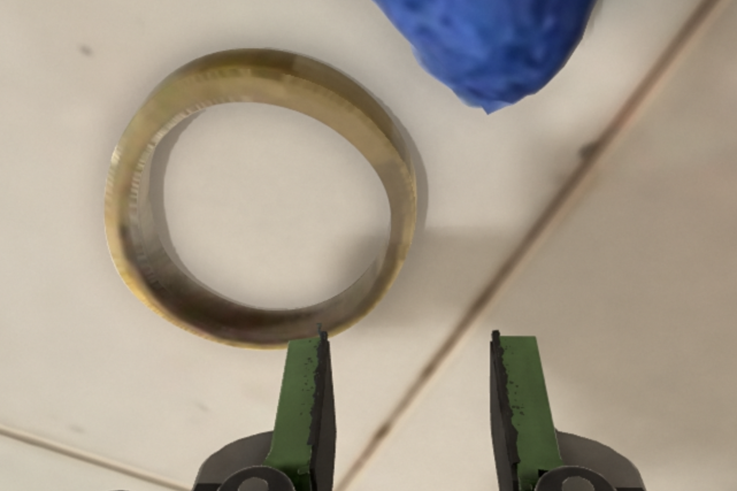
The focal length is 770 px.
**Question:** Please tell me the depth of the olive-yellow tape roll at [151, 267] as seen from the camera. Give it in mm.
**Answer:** ~214 millimeters

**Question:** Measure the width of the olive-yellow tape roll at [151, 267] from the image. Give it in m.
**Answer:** ~0.080 meters

